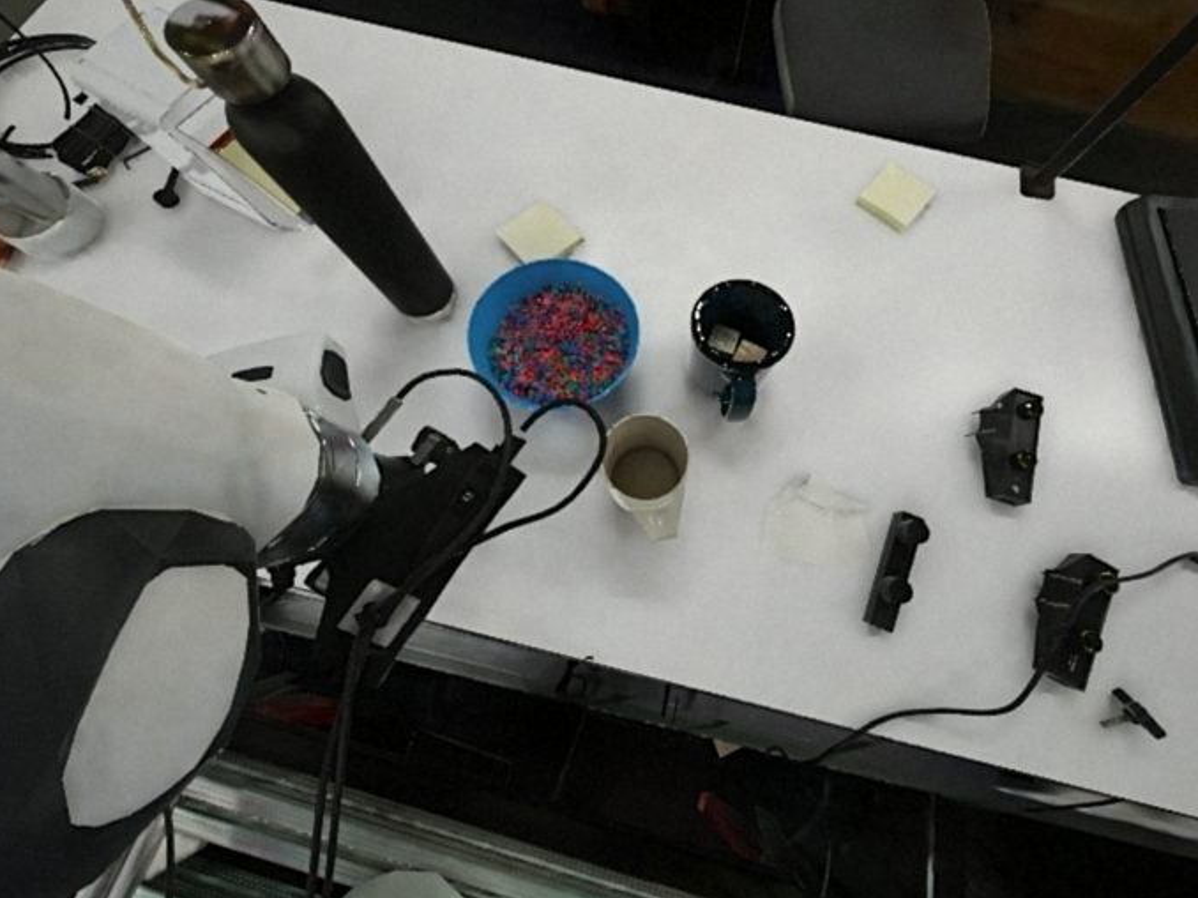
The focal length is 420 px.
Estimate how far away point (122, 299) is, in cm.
49.7
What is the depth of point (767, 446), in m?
0.483
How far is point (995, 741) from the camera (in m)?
0.413
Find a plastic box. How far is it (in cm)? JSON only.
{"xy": [124, 91], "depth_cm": 40.5}
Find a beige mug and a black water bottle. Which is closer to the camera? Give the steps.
Beige mug: at (654, 485), depth ≈ 46.1 cm
Black water bottle: at (352, 197), depth ≈ 34.4 cm
Depths: 34.4 < 46.1
Closer to the camera: black water bottle
